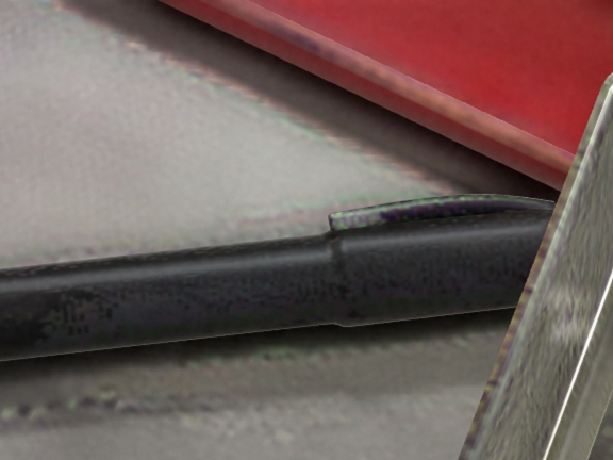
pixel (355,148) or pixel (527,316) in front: Pixel (527,316)
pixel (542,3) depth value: 57.3 centimeters
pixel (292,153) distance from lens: 57.1 centimeters
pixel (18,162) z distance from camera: 56.6 centimeters
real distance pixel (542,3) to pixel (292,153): 5.6 centimeters
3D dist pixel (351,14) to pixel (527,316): 13.2 centimeters
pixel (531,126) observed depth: 56.2 centimeters
